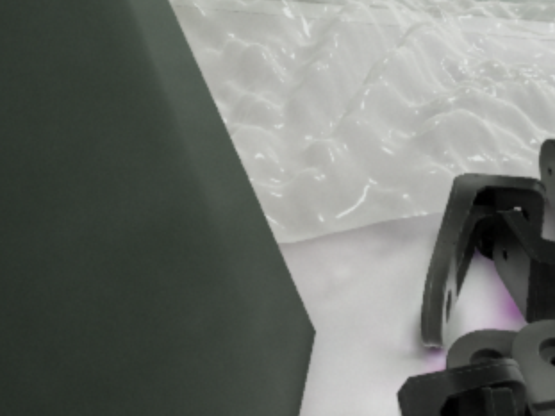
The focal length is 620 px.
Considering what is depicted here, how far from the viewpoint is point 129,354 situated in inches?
5.69

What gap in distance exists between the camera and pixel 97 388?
0.434 feet

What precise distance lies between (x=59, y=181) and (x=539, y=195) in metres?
0.204

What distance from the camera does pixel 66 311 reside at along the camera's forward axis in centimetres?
12.7

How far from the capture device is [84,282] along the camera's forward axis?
5.25 inches

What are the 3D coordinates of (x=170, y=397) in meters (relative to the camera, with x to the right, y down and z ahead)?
(-0.025, 0.046, 0.158)

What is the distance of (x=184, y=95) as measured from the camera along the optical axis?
0.677 ft

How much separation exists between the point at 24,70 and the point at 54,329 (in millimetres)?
49

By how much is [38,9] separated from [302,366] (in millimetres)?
158

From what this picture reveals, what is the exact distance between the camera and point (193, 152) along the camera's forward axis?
0.648 ft

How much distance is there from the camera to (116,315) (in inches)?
5.60

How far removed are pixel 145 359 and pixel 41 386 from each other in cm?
3.5

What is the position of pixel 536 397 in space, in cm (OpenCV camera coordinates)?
(8.5, 6.3, 19.4)

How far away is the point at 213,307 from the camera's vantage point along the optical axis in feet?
0.611

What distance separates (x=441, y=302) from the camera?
0.730 feet

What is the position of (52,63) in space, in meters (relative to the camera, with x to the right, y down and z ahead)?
(-0.045, -0.030, 0.137)
